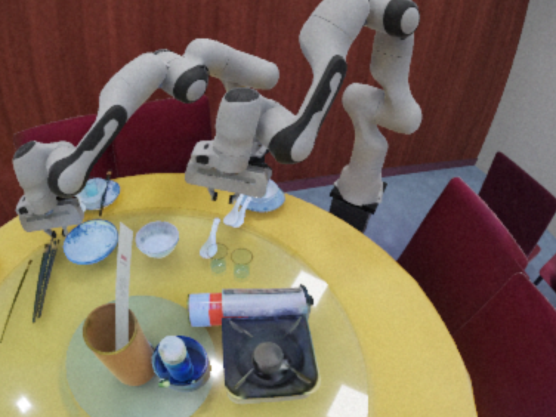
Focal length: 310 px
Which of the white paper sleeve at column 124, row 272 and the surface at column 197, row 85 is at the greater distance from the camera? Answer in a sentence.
The surface at column 197, row 85 is more distant.
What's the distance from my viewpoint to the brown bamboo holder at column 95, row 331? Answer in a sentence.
Its depth is about 44.1 cm.
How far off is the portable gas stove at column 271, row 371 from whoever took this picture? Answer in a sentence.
The depth is 49.1 cm.
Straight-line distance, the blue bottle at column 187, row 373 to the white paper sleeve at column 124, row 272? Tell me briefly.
Around 22.4 cm.
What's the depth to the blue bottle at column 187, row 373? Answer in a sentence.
It's about 49.2 cm away.
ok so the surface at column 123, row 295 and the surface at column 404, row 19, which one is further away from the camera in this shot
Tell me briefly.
the surface at column 404, row 19
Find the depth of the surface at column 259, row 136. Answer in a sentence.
The camera is 65.3 cm from the surface at column 259, row 136.
